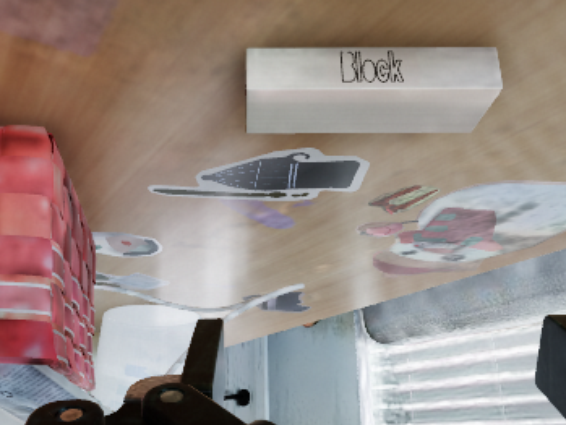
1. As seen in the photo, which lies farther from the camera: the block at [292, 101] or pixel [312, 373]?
Pixel [312, 373].
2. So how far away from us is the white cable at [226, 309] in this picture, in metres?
~0.410m.
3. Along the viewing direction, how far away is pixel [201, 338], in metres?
~0.137m.
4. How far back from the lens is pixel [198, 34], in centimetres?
~17.0cm.
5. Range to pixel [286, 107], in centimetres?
~17.8cm.
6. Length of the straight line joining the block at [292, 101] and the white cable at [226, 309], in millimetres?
~261mm.
